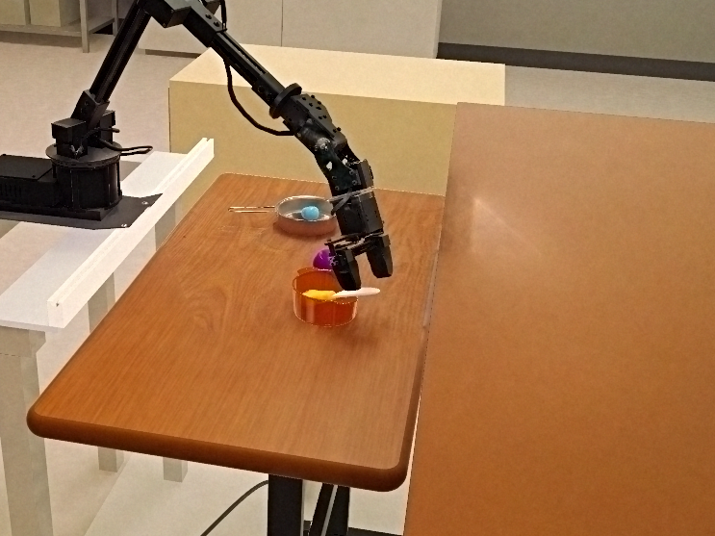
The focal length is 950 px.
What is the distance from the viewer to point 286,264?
131.5 centimetres

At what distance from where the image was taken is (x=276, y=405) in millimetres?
1007

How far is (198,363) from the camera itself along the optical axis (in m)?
1.072

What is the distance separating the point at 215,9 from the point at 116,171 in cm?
29.1

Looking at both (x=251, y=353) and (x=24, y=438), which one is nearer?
(x=251, y=353)

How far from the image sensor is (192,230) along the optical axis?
1400 millimetres

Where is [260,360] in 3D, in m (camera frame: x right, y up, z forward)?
(-0.111, -0.105, 1.086)

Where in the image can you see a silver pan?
(322, 205)

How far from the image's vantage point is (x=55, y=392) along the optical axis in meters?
1.003

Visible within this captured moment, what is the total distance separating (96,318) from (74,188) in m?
0.576

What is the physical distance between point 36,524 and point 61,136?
20.36 inches

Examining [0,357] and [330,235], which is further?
[330,235]

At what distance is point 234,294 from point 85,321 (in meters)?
1.406

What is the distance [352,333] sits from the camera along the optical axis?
45.44 inches

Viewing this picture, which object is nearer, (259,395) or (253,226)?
(259,395)

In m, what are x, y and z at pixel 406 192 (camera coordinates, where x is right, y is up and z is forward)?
(0.081, 0.125, 1.585)

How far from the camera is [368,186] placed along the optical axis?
1.103 meters

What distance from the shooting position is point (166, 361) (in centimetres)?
107.2
